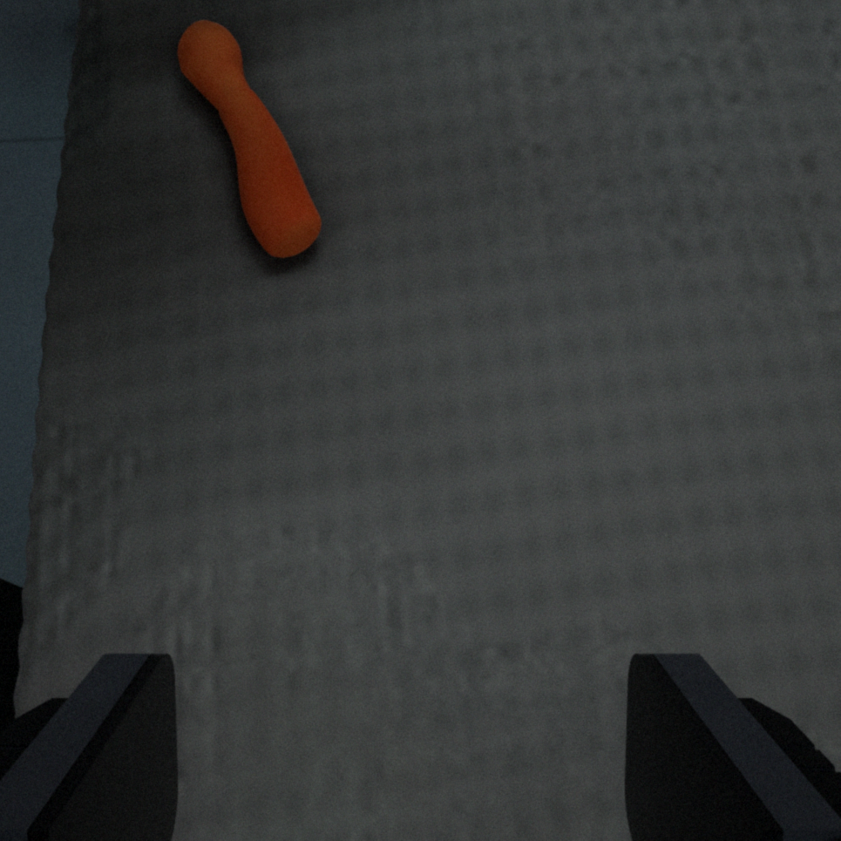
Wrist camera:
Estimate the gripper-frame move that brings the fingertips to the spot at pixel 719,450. Right: 75 mm / up: 12 mm / forward: 119 mm.
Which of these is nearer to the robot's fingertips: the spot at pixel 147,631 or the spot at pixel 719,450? The spot at pixel 147,631.
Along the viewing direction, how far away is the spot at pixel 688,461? 219 mm.
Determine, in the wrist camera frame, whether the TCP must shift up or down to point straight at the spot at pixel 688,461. Up.
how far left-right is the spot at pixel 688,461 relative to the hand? Right: 68 mm.
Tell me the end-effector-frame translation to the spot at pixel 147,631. Left: 55 mm / down: 24 mm / forward: 99 mm.
